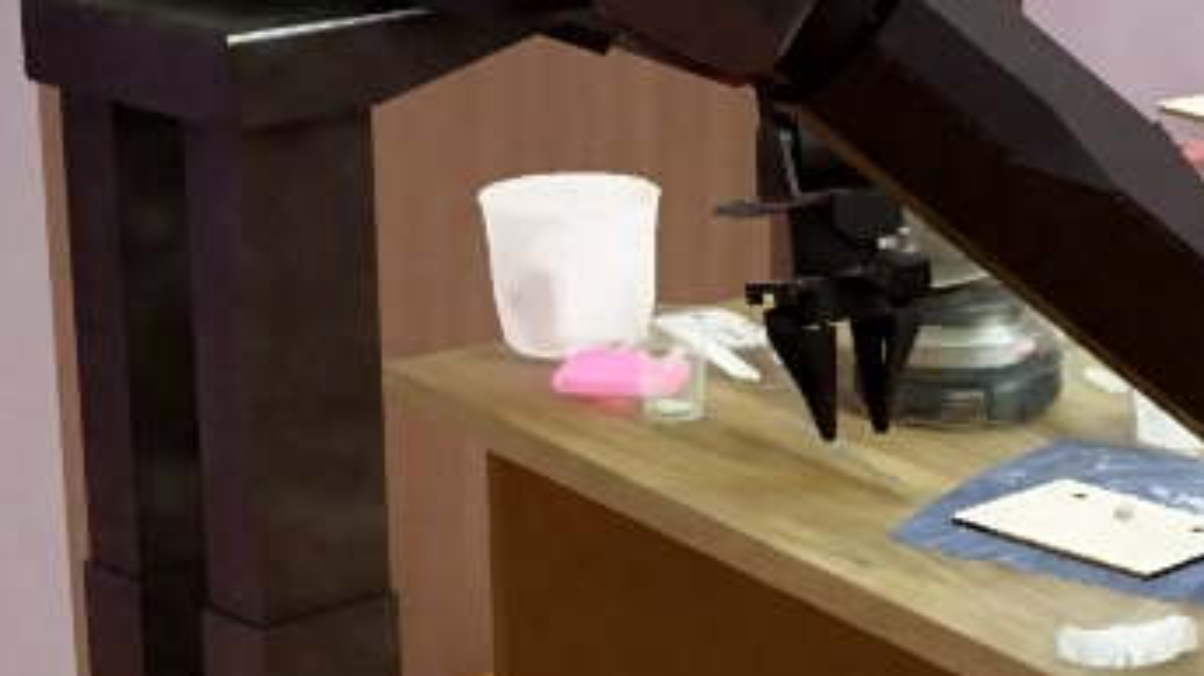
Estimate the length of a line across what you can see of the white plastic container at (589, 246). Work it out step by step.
Real span ≈ 10.9 cm
Opposite edges: (493, 266), (653, 266)
Span in pixels = 653 - 493 = 160 px
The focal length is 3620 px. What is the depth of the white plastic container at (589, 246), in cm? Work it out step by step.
Depth = focal length · real span / span in pixels = 3620 · 10.9 / 160 = 246.6 cm
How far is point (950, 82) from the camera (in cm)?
151.6
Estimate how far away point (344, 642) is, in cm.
162.2
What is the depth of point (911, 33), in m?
1.505
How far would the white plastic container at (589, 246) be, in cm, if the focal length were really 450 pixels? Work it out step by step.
Depth = focal length · real span / span in pixels = 450 · 10.9 / 160 = 30.7 cm
